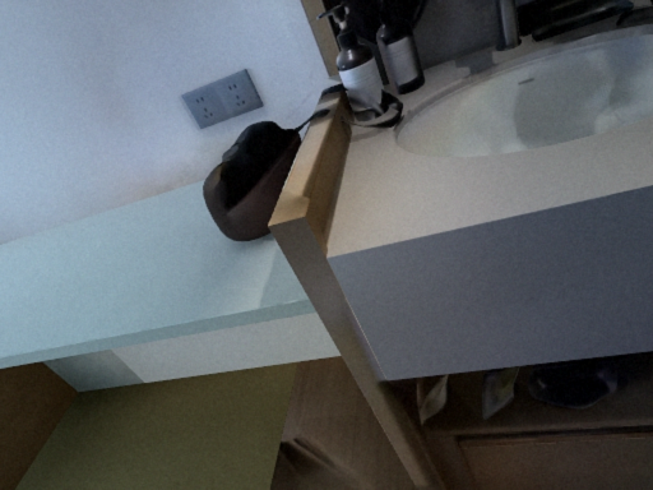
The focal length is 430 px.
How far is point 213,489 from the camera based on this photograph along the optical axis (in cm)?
127.1

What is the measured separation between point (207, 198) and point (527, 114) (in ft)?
1.839

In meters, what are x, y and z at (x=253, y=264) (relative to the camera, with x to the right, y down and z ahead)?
(-0.118, 0.032, 0.695)

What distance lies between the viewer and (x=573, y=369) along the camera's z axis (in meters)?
0.647

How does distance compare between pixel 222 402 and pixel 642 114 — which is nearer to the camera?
pixel 642 114

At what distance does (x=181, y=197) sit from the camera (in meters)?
1.069

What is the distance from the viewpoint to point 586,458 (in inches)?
28.01

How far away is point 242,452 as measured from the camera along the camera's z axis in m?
1.332

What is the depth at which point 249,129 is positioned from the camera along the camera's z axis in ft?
2.263

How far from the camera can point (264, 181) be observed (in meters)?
0.663

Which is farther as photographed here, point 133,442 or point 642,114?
point 133,442

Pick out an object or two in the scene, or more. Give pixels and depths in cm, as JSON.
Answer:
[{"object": "chrome tap", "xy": [503, 36], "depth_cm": 72.7}, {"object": "dark pump bottle", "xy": [352, 75], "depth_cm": 68.0}]

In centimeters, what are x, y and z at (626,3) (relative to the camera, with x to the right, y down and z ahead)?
(46.5, -37.5, 66.8)

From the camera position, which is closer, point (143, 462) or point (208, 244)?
point (208, 244)

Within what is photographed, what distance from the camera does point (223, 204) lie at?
0.700m

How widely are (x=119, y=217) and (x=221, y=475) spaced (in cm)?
81.5

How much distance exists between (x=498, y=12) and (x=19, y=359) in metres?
1.020

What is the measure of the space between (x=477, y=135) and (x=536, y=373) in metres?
0.399
